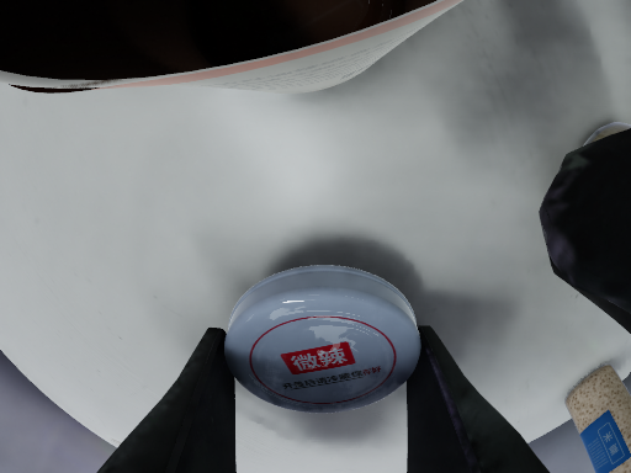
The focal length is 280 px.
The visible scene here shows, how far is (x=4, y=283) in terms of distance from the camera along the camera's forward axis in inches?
4.86

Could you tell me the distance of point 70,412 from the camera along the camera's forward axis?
0.235 m

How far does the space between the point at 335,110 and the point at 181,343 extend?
0.126m

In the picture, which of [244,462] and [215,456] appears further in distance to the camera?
[244,462]

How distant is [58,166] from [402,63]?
0.136 meters

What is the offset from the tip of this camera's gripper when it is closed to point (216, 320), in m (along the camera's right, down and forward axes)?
(-0.046, -0.004, 0.022)

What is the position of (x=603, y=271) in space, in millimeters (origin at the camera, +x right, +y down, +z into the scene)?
(21, 2, 13)

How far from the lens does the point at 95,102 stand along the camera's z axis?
73 mm

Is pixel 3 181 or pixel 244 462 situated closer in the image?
pixel 3 181

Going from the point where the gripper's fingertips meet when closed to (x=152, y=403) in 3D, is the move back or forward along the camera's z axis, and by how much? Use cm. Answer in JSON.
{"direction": "forward", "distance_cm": 7.2}

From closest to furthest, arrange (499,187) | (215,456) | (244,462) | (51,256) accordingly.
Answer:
(215,456) < (499,187) < (51,256) < (244,462)

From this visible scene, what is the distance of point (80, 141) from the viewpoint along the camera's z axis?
0.259ft

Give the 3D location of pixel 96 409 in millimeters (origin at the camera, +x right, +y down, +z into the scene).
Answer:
(-235, 186, 201)

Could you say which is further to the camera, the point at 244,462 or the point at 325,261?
the point at 244,462

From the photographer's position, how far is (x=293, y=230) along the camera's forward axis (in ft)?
0.308

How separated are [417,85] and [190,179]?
0.076 metres

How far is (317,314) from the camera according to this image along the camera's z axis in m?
0.070

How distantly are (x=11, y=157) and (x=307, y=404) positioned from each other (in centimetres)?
18.1

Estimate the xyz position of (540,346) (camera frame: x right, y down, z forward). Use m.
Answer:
(0.135, 0.066, 0.124)

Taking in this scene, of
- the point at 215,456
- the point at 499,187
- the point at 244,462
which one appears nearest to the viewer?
the point at 215,456

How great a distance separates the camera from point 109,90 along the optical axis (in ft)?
0.233

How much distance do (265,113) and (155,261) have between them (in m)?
0.073

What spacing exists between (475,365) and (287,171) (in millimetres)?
139

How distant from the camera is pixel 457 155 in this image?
7.9cm

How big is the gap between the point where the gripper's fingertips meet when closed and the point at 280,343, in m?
0.025

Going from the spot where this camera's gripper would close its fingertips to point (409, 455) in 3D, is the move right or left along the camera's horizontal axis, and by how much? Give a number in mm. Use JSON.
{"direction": "right", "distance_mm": 31}

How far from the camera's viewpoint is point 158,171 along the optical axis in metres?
0.085
